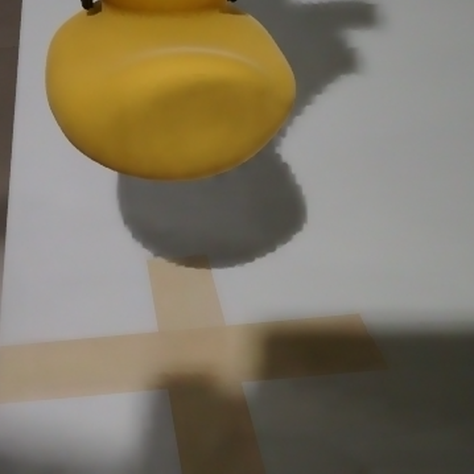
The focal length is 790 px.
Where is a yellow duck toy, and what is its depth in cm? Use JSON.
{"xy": [145, 116], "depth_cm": 19.3}
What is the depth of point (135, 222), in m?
0.314
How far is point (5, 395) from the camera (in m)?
0.251
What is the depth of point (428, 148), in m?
0.348
